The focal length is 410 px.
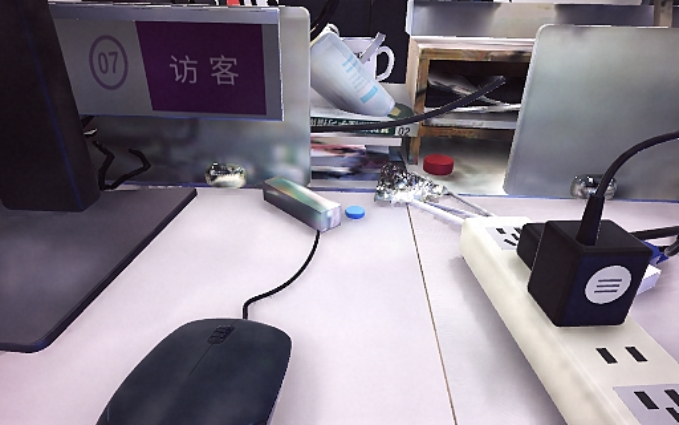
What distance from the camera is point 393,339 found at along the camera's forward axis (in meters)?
0.234

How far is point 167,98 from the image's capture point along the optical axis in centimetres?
37.2

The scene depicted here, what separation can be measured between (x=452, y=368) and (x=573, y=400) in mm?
57

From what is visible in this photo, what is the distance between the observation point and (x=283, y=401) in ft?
0.644

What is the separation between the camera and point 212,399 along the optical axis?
156 mm

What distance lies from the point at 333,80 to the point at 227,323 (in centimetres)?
30.4

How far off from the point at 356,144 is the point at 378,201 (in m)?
0.082

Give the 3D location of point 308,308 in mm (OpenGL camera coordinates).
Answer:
(-20, -60, -256)

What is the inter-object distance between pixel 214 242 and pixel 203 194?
0.313 feet

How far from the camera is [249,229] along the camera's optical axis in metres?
0.343

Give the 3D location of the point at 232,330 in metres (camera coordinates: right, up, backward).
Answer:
(-0.052, -0.058, -0.201)

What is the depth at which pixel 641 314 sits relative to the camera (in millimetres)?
258

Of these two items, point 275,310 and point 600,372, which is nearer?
point 600,372

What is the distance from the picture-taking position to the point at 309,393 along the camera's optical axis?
0.658 ft

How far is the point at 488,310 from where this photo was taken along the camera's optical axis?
258mm

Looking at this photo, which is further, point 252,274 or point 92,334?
point 252,274

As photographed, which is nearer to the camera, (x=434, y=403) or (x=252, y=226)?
(x=434, y=403)
